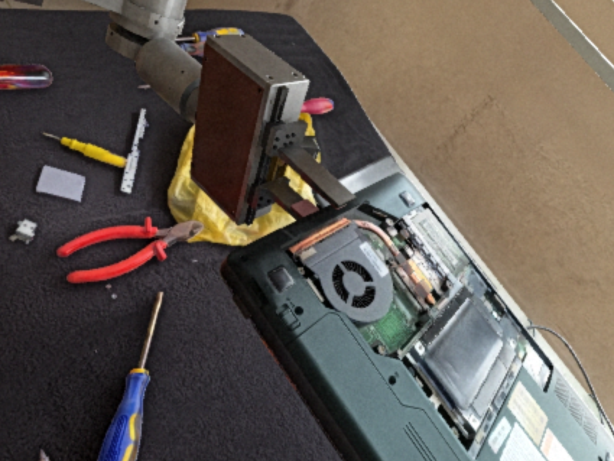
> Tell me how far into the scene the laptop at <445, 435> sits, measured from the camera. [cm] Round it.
26
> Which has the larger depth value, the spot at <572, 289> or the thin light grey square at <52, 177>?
spot at <572, 289>
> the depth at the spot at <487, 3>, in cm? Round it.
96
